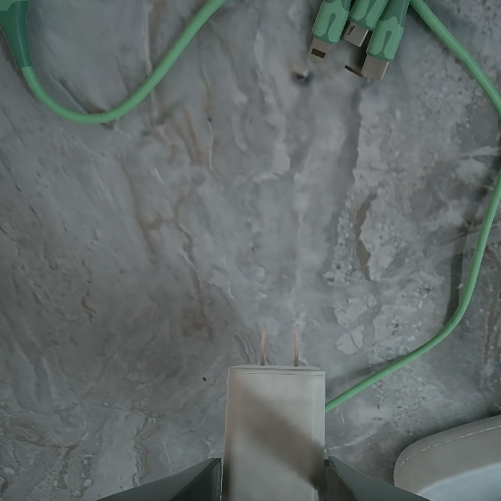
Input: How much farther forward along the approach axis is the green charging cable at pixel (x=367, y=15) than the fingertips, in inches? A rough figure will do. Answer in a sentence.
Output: The gripper's remaining advance to be level with the green charging cable at pixel (x=367, y=15) is 1 in.
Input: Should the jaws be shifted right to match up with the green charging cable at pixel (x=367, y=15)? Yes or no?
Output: Yes.
